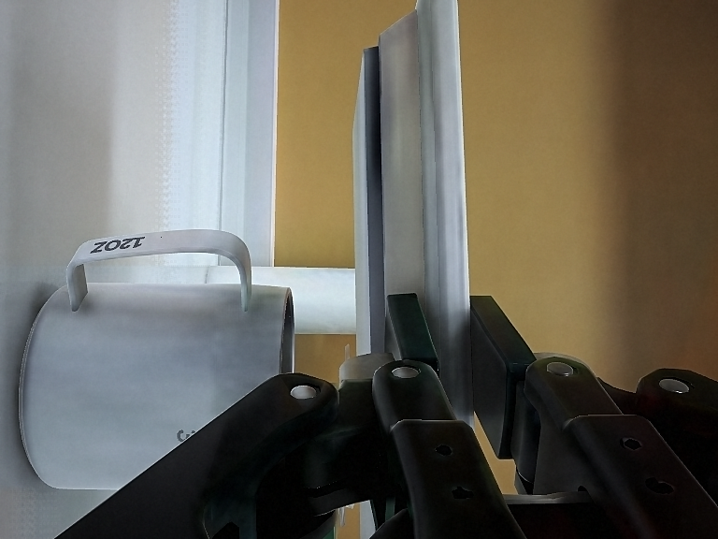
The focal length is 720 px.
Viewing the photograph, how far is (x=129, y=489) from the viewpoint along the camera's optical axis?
0.308 feet

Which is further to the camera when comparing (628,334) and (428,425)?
(628,334)

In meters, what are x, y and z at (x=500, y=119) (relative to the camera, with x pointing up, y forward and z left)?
(0.153, 0.732, -0.145)

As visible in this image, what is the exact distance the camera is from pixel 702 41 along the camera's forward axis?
74.6 cm

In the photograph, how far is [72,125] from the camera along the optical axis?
0.31 m

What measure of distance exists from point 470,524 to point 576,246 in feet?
2.21

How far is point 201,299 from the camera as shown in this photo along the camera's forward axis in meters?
0.28

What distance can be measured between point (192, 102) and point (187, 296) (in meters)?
0.31

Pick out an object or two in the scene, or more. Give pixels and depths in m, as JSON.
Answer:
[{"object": "white mug", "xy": [138, 380], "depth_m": 0.257}]

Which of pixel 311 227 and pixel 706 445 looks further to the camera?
pixel 311 227

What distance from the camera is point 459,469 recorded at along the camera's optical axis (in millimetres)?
93

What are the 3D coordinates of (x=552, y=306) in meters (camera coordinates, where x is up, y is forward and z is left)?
(-0.037, 0.714, -0.192)

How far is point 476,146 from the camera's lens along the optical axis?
728mm

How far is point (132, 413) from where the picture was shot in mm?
257

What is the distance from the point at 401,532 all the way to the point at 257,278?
541mm

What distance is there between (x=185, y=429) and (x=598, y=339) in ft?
1.79

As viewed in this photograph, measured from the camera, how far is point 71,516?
31.6 centimetres

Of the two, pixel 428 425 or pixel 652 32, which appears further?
pixel 652 32
